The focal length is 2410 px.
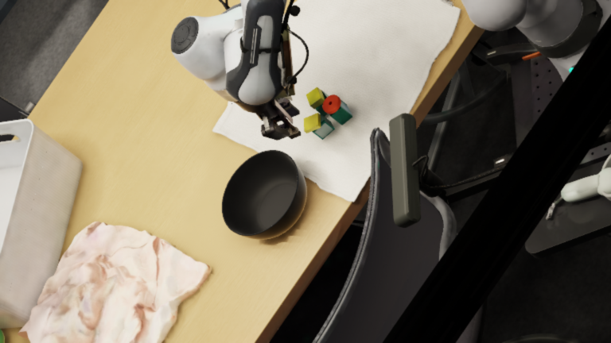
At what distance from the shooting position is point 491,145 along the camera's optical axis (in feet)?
18.17

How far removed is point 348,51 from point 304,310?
1.648 feet

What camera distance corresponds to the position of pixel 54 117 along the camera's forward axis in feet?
16.07

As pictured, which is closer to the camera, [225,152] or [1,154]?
[225,152]

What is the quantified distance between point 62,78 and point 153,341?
0.75 metres

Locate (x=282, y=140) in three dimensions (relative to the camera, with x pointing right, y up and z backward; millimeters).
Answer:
(-44, 58, -4478)

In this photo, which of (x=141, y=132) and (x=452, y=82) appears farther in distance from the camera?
(x=452, y=82)

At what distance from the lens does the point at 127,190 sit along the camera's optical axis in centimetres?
467.2

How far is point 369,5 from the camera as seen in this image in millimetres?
4497

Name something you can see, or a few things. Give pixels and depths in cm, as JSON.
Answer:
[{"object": "green block", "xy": [344, 115], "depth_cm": 438.3}, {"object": "thick yellow block", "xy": [315, 94], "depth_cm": 441.7}, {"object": "black bowl", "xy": [252, 195], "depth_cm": 444.2}, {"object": "teal-green block", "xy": [324, 121], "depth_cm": 438.3}, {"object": "pink cloth", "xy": [139, 293], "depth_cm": 446.2}]

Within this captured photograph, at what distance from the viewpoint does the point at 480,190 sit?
12.113 ft

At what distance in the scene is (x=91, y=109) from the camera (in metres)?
4.84

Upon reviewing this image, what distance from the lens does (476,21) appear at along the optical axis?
3.90 metres

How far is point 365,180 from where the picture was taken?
4305 millimetres

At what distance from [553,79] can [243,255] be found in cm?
65.3

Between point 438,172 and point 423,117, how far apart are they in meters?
1.27

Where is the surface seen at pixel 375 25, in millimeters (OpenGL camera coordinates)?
(129, 272, -4466)

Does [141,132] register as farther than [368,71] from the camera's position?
Yes
